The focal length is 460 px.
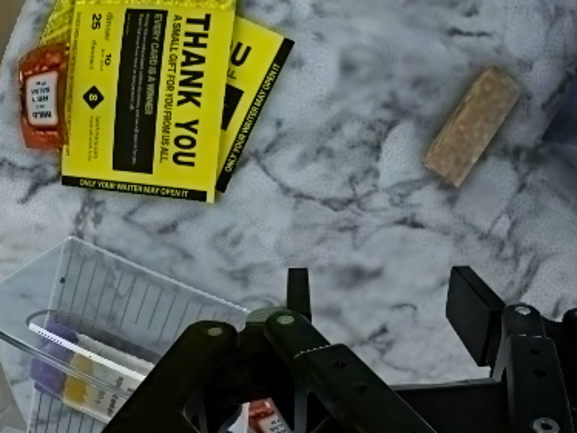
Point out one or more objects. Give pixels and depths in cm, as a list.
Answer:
- wooden block (454, 144): 25.9 cm
- leaflet (242, 99): 26.4 cm
- yellow packet (136, 65): 25.5 cm
- red sauce packet (39, 76): 24.6 cm

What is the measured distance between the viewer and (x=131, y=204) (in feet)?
0.925

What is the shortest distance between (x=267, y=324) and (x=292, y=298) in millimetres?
23

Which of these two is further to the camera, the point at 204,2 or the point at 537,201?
the point at 537,201

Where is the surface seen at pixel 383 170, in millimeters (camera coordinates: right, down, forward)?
(58, -29, 278)

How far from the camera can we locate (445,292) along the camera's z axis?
300 millimetres

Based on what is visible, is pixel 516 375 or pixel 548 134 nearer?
pixel 516 375

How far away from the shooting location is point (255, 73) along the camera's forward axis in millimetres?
260

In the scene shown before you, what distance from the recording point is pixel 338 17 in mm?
254

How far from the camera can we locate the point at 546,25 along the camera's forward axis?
9.96 inches

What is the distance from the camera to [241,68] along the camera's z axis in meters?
0.260

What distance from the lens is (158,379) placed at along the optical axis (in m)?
0.091

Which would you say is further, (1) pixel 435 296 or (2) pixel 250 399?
(1) pixel 435 296

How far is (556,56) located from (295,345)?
27.1 cm

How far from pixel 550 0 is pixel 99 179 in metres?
0.318

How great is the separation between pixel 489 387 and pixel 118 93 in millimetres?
251

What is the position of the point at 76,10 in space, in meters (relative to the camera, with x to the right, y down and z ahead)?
(-0.131, -0.129, 0.245)

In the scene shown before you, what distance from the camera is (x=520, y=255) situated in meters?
0.294
